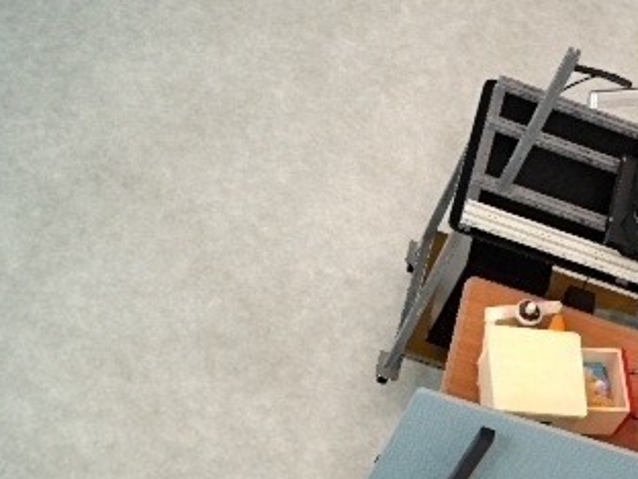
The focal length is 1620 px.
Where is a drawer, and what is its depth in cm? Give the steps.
Pixel: (620, 412)
Edge pixels: (614, 347), (614, 433)
Size in pixels = 433 - 347 = 86 px
True size ≈ 13.8 cm
Distance = focal length · true size / size in pixels = 1620 · 13.8 / 86 = 260.0 cm
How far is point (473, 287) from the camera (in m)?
2.711
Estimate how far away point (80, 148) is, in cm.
338.4
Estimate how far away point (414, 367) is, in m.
3.365
